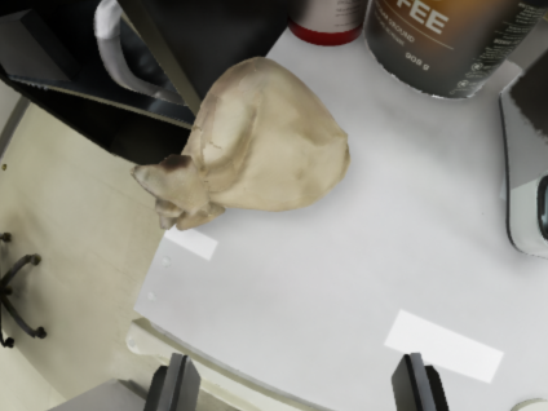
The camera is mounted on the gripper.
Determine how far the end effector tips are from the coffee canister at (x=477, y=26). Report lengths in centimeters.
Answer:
About 24.9 cm straight-line.
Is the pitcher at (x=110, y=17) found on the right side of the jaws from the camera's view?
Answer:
Nope
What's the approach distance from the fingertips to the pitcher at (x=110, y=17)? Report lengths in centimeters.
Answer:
That'd be 16.3 cm.
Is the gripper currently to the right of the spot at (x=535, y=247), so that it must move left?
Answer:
Nope
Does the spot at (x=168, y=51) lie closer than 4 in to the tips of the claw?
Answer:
Nope
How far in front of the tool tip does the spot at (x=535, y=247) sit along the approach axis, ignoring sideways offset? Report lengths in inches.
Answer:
3.8 in from the fingertips.
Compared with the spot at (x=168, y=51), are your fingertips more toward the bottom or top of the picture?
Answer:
The fingertips are nearer the bottom of the picture than the spot at (x=168, y=51).
